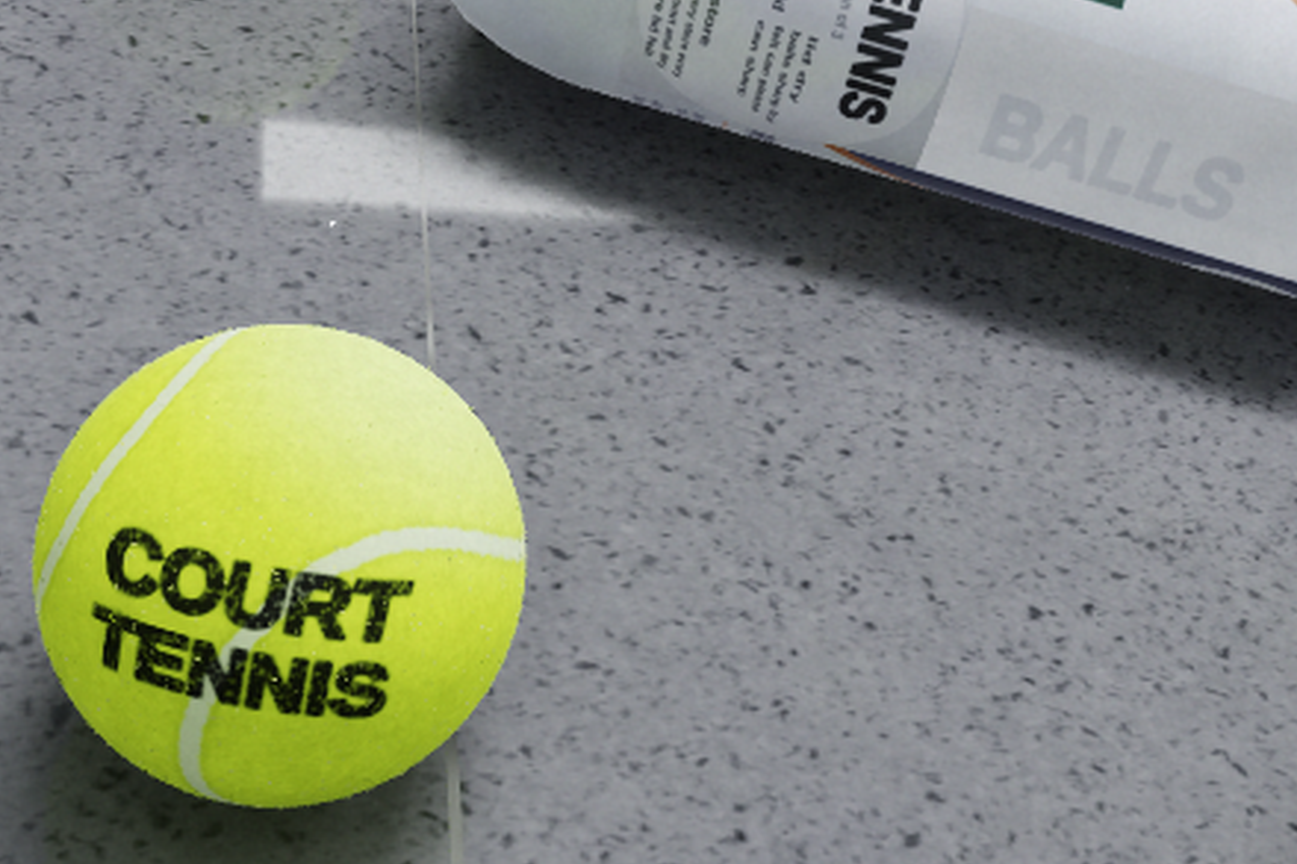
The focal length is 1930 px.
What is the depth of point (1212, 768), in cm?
32.6
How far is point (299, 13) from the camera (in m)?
0.421
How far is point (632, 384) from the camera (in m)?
0.361
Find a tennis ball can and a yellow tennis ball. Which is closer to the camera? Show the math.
Tennis ball can: pixel (962, 84), depth ≈ 37.8 cm
Yellow tennis ball: pixel (228, 626), depth ≈ 23.9 cm
Compare the depths: 23.9 < 37.8
Closer to the camera: yellow tennis ball
